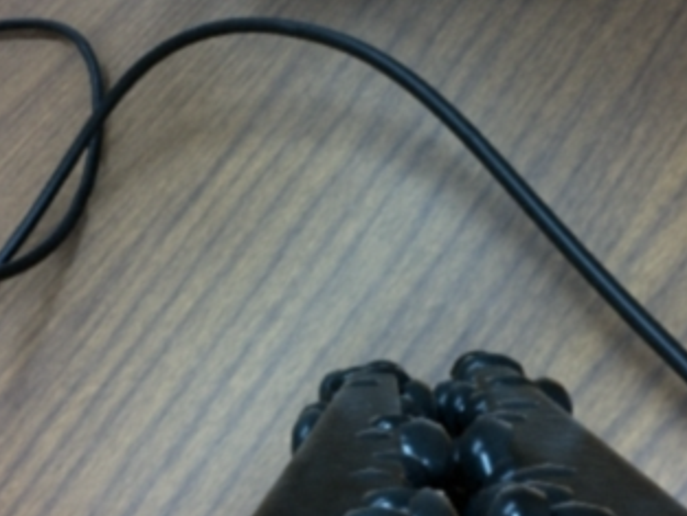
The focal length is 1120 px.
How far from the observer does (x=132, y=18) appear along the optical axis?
1.199ft

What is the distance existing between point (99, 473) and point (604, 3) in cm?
16.5

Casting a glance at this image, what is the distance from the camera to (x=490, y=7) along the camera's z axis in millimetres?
293

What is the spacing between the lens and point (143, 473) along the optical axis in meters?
0.241

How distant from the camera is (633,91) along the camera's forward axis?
25.3 centimetres

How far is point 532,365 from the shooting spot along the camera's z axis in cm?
21.8

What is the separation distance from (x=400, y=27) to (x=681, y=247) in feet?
0.377

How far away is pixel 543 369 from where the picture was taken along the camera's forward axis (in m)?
0.216

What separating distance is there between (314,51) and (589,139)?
95 mm

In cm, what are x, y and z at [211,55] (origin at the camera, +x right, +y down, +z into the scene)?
(-3.9, -6.0, 33.3)

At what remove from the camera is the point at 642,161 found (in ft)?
0.784

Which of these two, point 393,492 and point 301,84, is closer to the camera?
point 393,492

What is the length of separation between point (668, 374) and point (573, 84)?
8.5 cm

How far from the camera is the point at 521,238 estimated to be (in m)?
0.239

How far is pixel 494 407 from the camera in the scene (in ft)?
0.227

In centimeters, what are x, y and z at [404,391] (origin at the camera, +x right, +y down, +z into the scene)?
(0.4, 0.9, 7.6)

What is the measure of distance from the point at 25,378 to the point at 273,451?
3.12 inches

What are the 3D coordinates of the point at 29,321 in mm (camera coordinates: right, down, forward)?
(-81, 16, 289)

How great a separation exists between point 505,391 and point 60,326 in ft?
0.743
